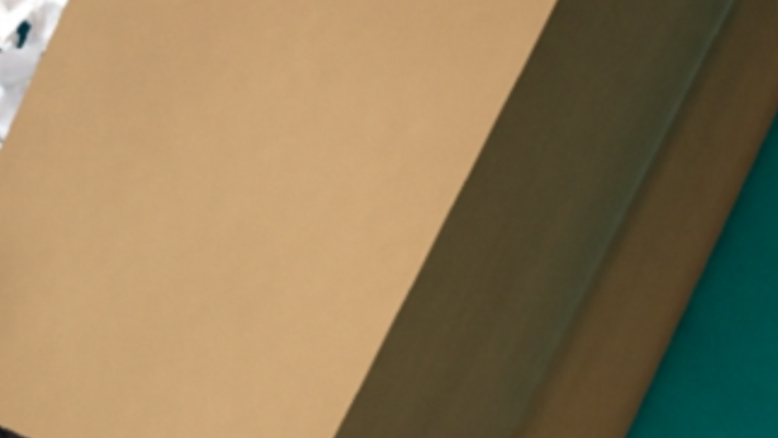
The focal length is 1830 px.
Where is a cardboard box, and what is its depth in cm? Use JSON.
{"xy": [474, 214], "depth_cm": 105.4}
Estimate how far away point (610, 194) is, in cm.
120.5
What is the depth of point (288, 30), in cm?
114.6
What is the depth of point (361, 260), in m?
1.065
